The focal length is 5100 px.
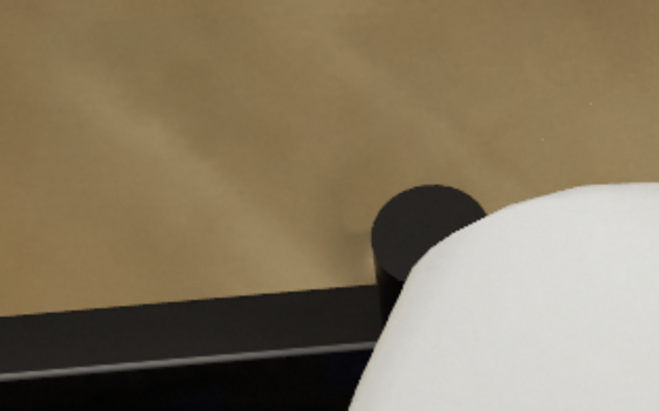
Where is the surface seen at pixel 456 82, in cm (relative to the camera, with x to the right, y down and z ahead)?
(6.1, -5.9, 244.0)

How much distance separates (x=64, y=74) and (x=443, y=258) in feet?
5.26

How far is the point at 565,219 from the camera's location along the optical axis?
851mm

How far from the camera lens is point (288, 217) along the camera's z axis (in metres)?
2.41

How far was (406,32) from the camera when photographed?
245.8 cm

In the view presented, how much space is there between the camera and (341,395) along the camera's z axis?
3.718 ft

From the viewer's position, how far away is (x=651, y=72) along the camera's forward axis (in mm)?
2435

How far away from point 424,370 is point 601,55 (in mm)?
1606

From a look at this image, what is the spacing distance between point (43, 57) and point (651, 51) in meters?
0.29

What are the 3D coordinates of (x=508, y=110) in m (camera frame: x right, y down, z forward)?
(0.086, -0.046, 2.429)

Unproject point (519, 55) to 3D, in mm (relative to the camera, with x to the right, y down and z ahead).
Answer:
(91, -72, 2446)

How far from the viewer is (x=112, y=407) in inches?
44.59

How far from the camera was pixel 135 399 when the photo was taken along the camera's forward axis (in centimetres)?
113.0

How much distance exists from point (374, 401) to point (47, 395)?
283 mm

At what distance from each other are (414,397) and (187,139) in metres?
1.60

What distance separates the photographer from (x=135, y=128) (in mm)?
2440

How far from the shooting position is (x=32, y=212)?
241.9 centimetres
